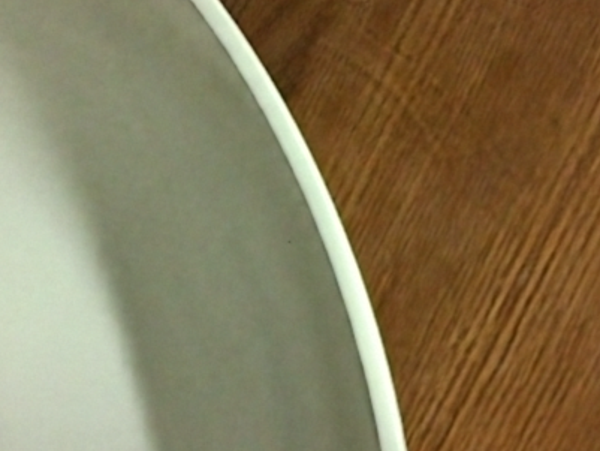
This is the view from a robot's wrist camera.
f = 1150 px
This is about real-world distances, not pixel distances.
The straight-line distance between pixel (162, 360) and pixel (48, 117) is 3.8cm.
Of pixel (241, 438) and pixel (397, 146), the camera is closer to pixel (241, 438).
Pixel (162, 360) appears at a camera distance of 15.5cm.
The camera is separated from pixel (422, 12) by 28.9cm.
Pixel (75, 102) lies at roughly 15.9cm from the camera.
distance from pixel (75, 102) to pixel (422, 12) is roughly 14.9cm
Between pixel (48, 117) and pixel (316, 280), the one closer to the camera is pixel (316, 280).
The straight-line distance between pixel (316, 280) and pixel (241, 438) is 2.9cm.
